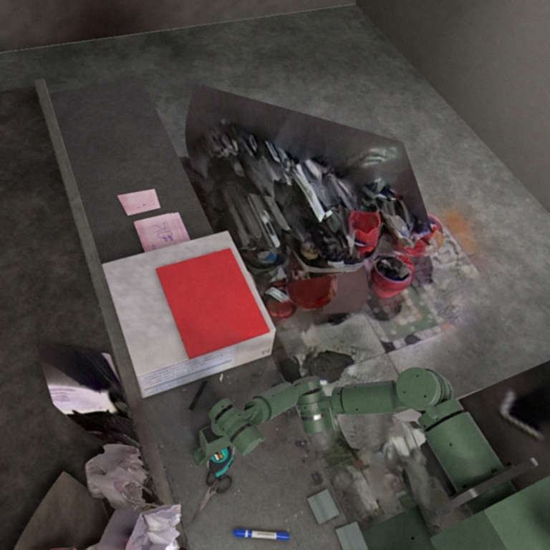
Edge to edge, how wide is the white carton at (135,276)? [m] 0.42 meters
Ignore everything else; how wide is the red folder at (229,312)? [m] The red folder at (229,312): about 0.25 meters.
